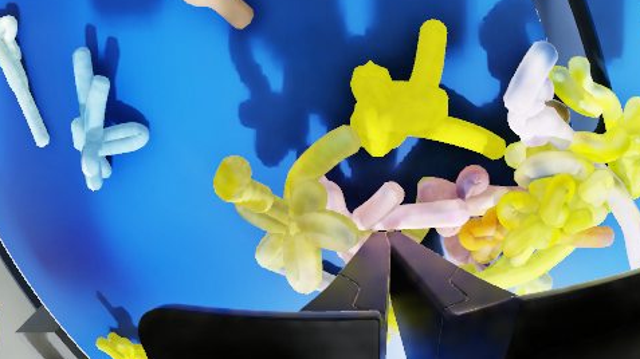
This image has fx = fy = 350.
forward distance from the jaw tips along the tool axis to the yellow flower seen at x=132, y=352 (mm) ... 25
planar TCP move to the yellow flower seen at x=132, y=352 (mm) ... left by 138 and down by 94
offset from gripper axis to the spot at x=95, y=62 (mm) ... left by 113 and up by 63
the spot at x=391, y=48 offset from fingertips (mm) ... right by 2, up by 60 and forward by 10
gripper advance needed to reach the spot at x=95, y=62 (mm) ... 22
